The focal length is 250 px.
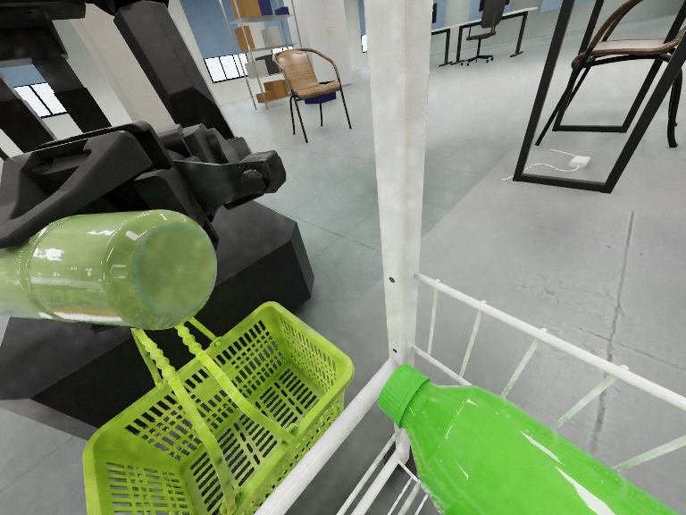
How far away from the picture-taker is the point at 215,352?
466 mm

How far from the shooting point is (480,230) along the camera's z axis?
899 mm

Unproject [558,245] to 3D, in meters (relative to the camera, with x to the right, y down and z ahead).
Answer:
(0.681, -0.038, 0.777)

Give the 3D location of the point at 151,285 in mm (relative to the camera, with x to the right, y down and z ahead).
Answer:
(-76, 11, 97)

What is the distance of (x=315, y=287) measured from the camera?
2.645 ft

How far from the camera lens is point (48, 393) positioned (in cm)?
38.4

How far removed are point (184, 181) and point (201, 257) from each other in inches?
3.95

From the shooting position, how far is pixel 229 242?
63.0 cm

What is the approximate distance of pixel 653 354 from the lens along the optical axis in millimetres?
500

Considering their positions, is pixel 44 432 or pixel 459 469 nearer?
pixel 459 469

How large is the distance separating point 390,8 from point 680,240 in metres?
1.16

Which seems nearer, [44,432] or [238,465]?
[238,465]

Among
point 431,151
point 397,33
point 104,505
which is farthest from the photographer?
point 431,151

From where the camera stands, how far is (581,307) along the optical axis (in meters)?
0.60

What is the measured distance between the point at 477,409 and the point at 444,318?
1.879 ft

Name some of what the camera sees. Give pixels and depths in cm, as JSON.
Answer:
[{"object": "green basket", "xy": [242, 498], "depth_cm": 28.8}, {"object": "pale green plastic bottle", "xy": [97, 288], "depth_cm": 8.7}, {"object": "chair", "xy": [644, 50], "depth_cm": 103.9}, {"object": "white rack", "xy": [391, 101], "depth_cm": 8.1}]

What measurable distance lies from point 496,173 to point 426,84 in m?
1.41

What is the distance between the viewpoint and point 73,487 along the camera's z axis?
0.48 m
